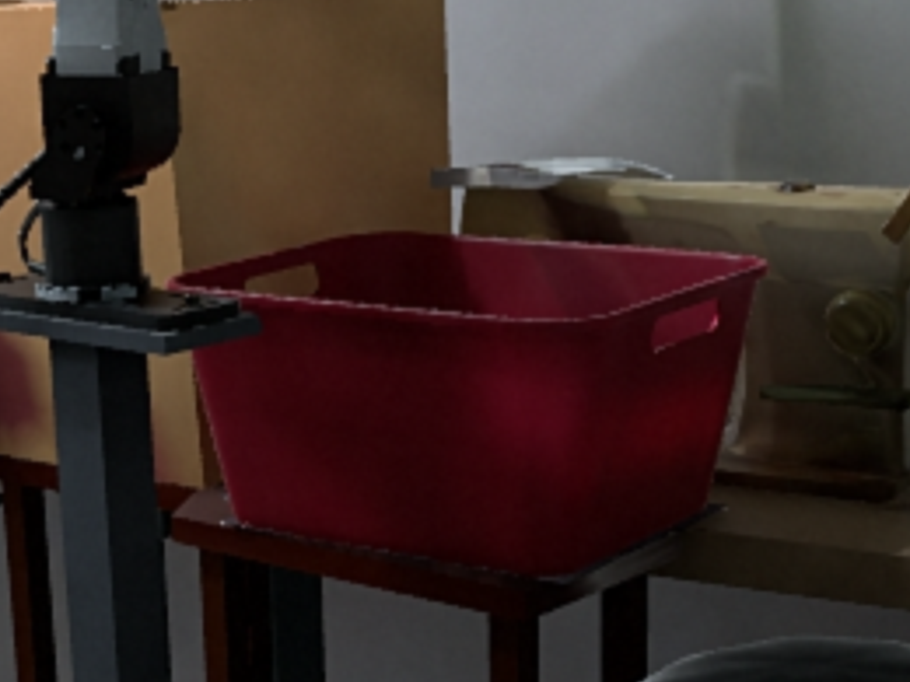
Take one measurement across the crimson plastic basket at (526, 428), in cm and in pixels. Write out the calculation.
Actual span ≈ 36.8 cm
Opposite edges: (200, 388), (724, 423)
Apparent span = √((724 - 200)² + (423 - 388)²) = 525 px
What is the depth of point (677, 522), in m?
1.624
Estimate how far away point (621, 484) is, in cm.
152.9
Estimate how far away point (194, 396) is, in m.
1.755
